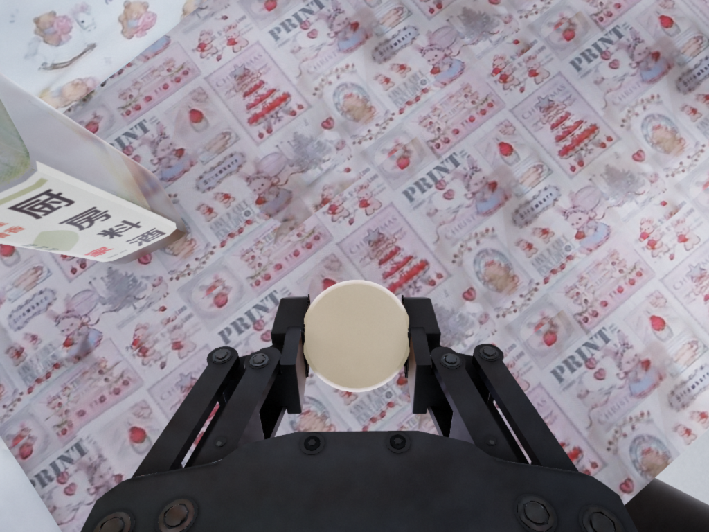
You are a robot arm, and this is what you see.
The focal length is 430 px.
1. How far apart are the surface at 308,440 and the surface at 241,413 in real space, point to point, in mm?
18 mm.
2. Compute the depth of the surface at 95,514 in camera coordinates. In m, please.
0.073 m.
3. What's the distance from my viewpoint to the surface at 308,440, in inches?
3.3 in.
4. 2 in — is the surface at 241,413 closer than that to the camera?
No.
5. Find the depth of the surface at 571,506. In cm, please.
7.2 cm.
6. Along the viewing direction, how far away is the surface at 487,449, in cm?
8.6 cm.
